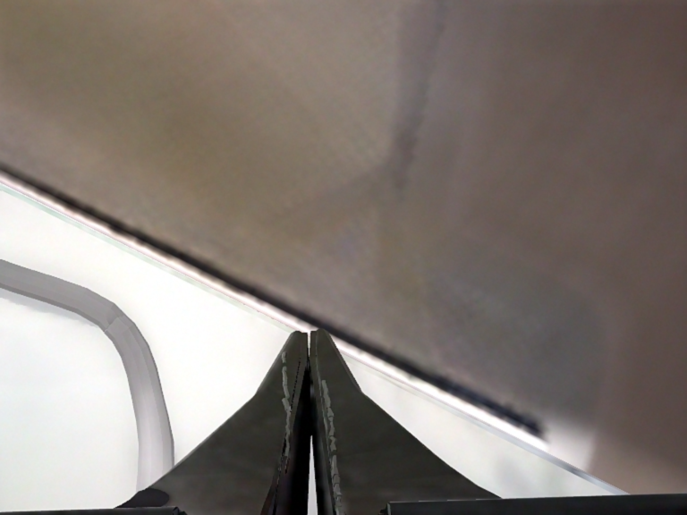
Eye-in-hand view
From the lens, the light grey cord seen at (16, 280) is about 0.146 m away.
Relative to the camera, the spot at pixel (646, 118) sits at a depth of 0.162 m.
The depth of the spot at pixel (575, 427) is 0.150 m.
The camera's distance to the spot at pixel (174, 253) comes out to 0.156 m.
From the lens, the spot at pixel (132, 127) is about 0.161 m away.
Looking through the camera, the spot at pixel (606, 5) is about 0.167 m away.
